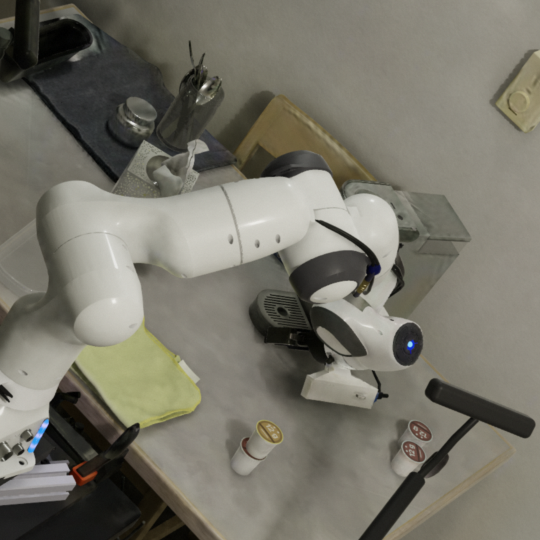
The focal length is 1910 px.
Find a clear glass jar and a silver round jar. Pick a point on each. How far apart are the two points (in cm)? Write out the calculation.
Clear glass jar: at (191, 113), depth: about 345.4 cm
Silver round jar: at (120, 122), depth: about 341.6 cm
Difference in the image plane: about 12.8 cm
Depth difference = 345.4 - 341.6 = 3.8 cm
Distance = sqrt(difference in the image plane^2 + depth difference^2) = sqrt(12.8^2 + 3.8^2) = 13.4 cm
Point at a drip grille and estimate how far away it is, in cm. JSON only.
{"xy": [265, 293], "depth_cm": 330.4}
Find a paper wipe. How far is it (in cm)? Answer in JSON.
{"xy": [182, 170], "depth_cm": 322.3}
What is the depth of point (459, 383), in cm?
361.4
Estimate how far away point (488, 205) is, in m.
3.47
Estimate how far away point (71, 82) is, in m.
3.49
